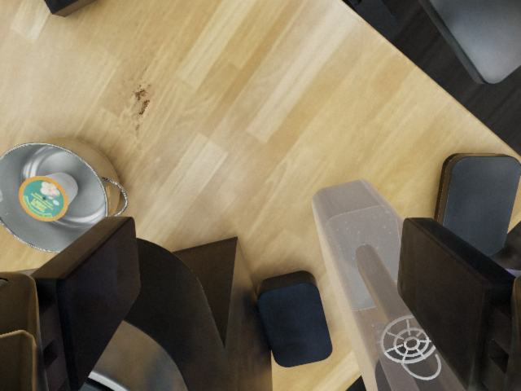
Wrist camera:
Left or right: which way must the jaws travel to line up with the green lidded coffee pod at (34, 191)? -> Left.
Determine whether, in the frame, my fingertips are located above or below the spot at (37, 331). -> Above.
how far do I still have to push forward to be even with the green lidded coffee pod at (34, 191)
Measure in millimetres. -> 289 millimetres.
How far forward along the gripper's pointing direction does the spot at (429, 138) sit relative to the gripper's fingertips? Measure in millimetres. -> 333 millimetres.
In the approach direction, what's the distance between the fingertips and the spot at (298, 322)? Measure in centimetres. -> 32.0 centimetres.
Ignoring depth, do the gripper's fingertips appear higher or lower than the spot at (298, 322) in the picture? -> Higher.
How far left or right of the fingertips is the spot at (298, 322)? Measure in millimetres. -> Right by 45 millimetres.
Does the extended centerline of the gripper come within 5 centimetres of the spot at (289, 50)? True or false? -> False.
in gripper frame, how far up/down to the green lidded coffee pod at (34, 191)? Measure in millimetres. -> Down by 54 millimetres.
